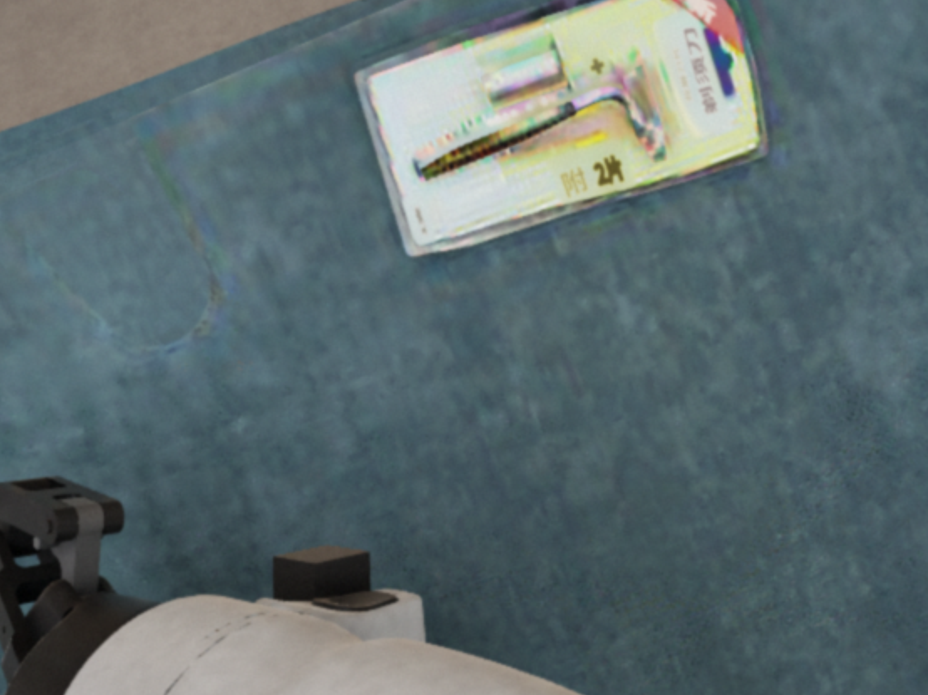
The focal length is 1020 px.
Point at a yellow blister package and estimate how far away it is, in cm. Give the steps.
Location: (555, 91)
Endpoints: (378, 164), (750, 48)
Apparent span = sqrt((750 - 378)^2 + (164 - 48)^2) = 390 px
Physical span: about 19.8 cm
Depth = focal length * physical span / apparent span = 1020 * 19.8 / 390 = 51.8 cm
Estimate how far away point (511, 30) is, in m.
0.52
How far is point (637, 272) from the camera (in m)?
0.52
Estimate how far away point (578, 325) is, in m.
0.52
